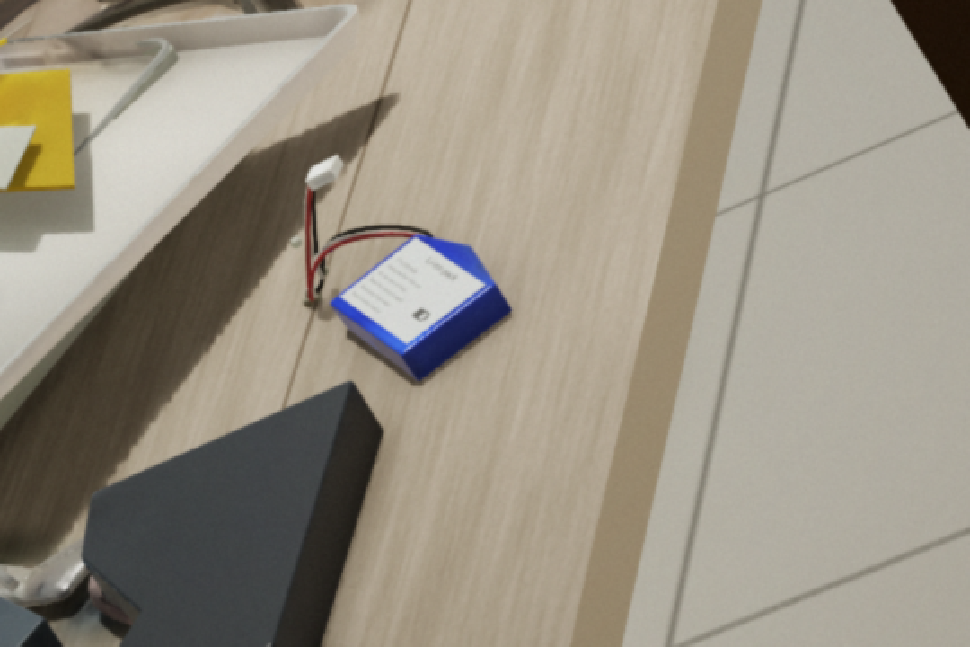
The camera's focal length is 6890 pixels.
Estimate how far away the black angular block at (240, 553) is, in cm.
205.4
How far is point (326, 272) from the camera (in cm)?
221.2
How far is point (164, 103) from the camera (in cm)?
231.6
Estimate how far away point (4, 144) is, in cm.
227.3
